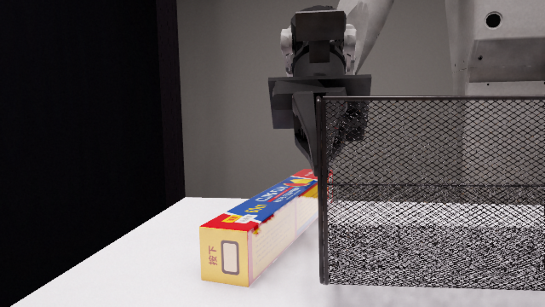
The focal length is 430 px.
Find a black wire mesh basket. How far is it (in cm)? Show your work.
Position in the image: (320, 110)
Edge pixels: (317, 192), (542, 192)
Apparent span = 542 - 317 = 225 px
Actual span ~ 16.1 cm
Distance = focal length * actual span / apparent span = 430 * 16.1 / 225 = 30.8 cm
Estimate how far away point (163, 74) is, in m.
2.160
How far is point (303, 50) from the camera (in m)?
0.472
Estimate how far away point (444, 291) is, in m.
0.375
